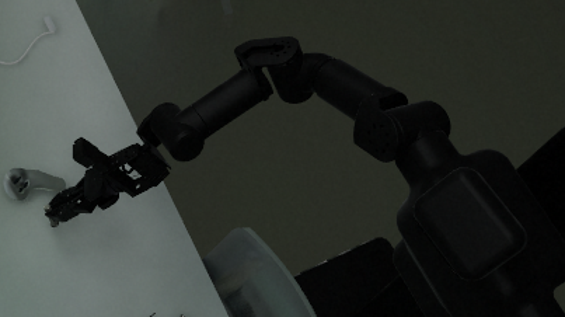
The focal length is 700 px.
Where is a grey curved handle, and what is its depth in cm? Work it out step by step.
Pixel: (14, 188)
Opposite edges: (2, 184), (65, 184)
Span in pixels = 65 - 2 = 63 px
Real span ≈ 13.5 cm
Depth = focal length * real span / span in pixels = 700 * 13.5 / 63 = 150.0 cm
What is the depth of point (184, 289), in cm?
158.1
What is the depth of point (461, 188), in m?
1.019
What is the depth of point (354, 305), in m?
2.183
